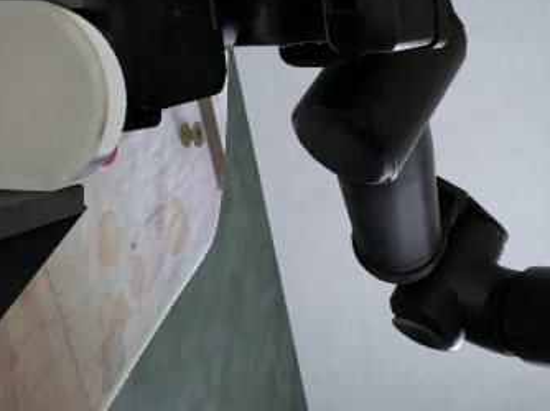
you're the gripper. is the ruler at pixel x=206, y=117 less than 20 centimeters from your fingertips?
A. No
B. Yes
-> A. No
